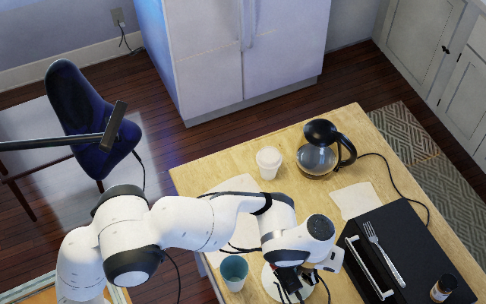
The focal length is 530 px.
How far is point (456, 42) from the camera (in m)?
2.76
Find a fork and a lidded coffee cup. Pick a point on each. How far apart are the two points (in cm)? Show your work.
Fork: at (398, 277), depth ≈ 148.1 cm
Lidded coffee cup: at (267, 156), depth ≈ 183.1 cm
Difference in the image plane ≈ 48.2 cm
Depth difference = 183.1 - 148.1 = 35.0 cm
Straight-line distance = √(difference in the image plane² + depth difference²) = √(48.2² + 35.0²) = 59.6 cm
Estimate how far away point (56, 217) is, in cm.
285.3
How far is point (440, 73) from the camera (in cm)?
296.0
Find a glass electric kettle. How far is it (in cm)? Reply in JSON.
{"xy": [311, 141], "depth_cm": 176.0}
